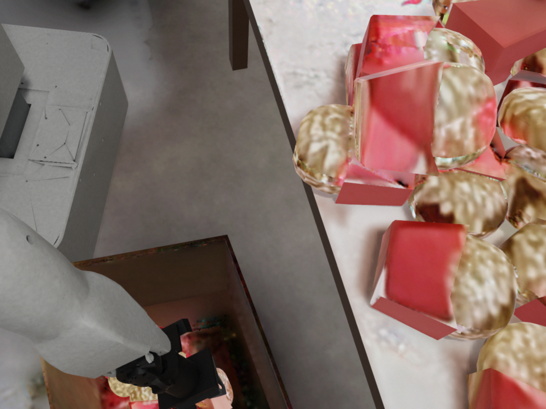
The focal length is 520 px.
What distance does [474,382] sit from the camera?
0.338m

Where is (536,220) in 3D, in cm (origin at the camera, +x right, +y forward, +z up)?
(18.4, 36.5, -1.1)

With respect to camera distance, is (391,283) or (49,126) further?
(49,126)

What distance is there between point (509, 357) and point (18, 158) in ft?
2.958

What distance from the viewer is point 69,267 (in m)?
0.583

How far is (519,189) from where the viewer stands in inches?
14.54

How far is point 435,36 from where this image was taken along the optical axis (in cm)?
38.7

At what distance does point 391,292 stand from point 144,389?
69.4 centimetres

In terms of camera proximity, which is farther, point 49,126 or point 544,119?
point 49,126

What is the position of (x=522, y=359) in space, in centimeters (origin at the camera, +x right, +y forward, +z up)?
(15.4, 32.3, -9.6)

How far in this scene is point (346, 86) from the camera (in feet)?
1.429

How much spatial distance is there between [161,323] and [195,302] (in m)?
0.073

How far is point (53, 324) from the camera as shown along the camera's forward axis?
567mm

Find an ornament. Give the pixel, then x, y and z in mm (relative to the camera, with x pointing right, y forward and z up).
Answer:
[422,257], at (99, 347, -35)

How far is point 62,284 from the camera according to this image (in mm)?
560

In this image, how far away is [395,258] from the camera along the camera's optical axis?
0.348 meters

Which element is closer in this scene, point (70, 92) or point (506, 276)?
point (506, 276)

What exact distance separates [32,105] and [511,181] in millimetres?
916
